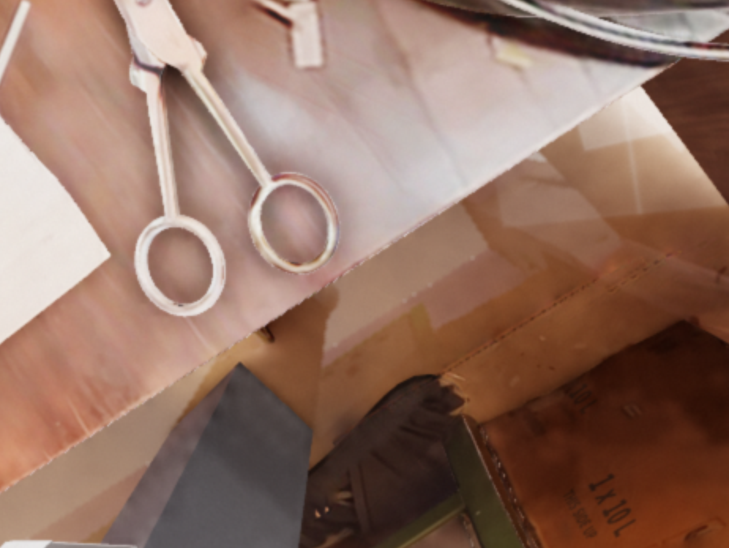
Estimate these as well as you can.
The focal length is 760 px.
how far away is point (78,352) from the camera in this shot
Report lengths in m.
0.228
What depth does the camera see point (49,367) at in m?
0.229
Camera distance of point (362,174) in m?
0.221
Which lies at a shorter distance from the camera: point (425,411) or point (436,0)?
point (436,0)
